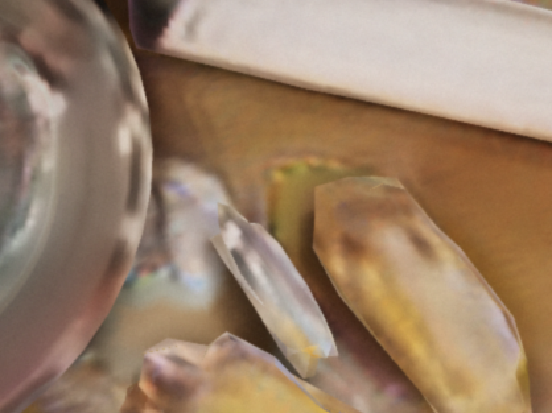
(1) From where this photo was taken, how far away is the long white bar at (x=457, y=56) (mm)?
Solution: 253
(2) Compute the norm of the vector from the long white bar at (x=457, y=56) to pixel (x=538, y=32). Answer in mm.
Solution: 20
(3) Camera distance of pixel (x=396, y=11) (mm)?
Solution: 255
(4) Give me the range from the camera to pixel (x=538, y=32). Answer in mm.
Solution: 252
